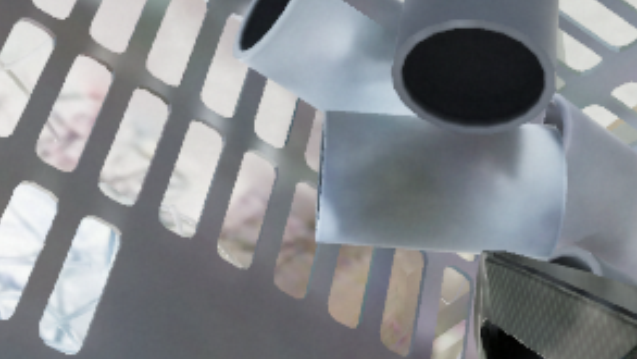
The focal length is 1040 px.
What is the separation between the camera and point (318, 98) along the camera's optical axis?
31.0cm

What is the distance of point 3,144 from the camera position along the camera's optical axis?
10.30 inches

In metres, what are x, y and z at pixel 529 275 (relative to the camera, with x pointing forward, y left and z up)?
(0.132, -0.026, -0.012)

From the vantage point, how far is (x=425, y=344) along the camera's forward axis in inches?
12.58

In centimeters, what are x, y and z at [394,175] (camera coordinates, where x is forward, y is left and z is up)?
(28.3, -2.0, 0.1)

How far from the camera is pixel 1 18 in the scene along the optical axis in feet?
0.902

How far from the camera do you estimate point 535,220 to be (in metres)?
0.286

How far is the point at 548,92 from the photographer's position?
0.273 meters

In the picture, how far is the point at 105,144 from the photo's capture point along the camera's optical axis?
0.280 metres

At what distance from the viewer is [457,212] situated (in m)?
0.285
